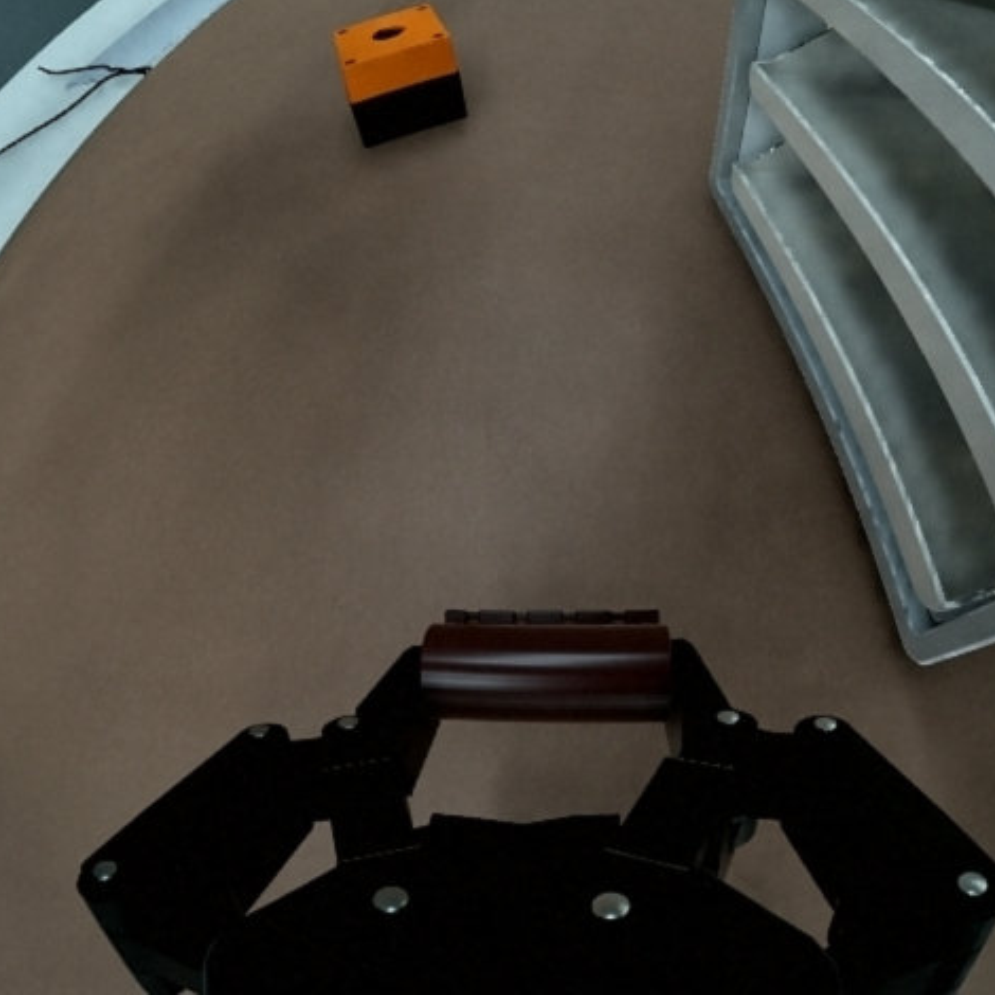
Camera distance of the dark maroon hollow cylinder at (464, 657)?
Options: 3 inches | 10 inches | 6 inches | 2 inches
-> 6 inches
